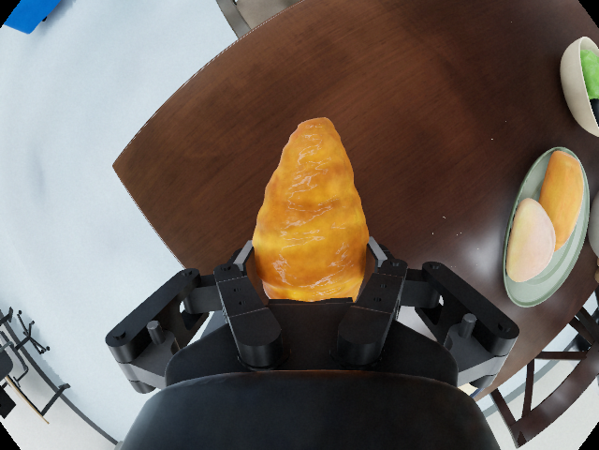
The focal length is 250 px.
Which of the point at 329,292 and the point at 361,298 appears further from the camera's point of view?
the point at 329,292

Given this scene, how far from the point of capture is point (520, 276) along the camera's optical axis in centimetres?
22.7

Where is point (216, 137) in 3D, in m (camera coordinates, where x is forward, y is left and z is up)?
(0.240, 0.088, 0.093)

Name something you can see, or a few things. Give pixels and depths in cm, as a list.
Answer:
- orange croissant (304, 263): 12.1 cm
- wooden dining chair (503, 411): 40.4 cm
- pale bread (535, 252): 20.0 cm

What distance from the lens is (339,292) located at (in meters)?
0.131

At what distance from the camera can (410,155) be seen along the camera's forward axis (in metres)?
0.238

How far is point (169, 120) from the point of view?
23.4cm

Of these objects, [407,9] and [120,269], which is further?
[120,269]

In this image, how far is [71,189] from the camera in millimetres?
1033

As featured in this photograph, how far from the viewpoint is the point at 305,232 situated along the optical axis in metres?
0.120

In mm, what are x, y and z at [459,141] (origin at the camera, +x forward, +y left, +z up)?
(230, -183, 96)

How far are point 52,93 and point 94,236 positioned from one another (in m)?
1.042

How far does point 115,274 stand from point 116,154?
0.702 m

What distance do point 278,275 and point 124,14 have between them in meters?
1.634

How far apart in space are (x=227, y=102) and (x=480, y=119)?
0.292 metres

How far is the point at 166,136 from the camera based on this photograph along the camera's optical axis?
0.786 feet

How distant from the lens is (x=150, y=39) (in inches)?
31.95

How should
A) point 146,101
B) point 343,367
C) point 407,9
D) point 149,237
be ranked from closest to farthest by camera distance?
point 343,367
point 407,9
point 146,101
point 149,237
